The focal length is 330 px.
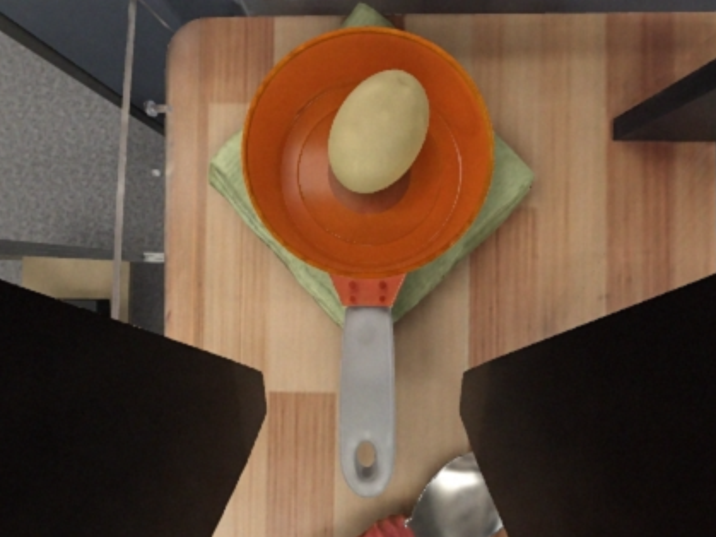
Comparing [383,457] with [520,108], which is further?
[520,108]

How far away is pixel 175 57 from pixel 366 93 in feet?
0.353

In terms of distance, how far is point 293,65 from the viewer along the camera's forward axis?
4.78 inches

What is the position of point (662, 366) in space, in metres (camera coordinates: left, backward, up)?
(-0.024, -0.026, -0.008)

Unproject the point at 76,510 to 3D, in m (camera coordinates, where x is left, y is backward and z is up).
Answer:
(0.025, -0.031, -0.022)

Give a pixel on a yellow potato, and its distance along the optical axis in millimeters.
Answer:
(376, 123), 109 millimeters

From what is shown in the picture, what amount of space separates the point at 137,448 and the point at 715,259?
212mm

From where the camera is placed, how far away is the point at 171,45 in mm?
158

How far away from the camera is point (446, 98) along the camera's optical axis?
13.0 cm

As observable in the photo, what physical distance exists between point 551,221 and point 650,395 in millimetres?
139

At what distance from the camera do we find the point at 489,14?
0.149 m

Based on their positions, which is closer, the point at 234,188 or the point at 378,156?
the point at 378,156

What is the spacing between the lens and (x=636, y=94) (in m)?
0.145

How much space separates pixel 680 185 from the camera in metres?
0.143

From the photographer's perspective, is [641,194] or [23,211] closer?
[641,194]

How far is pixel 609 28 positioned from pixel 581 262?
0.107 meters

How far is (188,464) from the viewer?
0.048m

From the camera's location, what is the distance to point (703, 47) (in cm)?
14.3
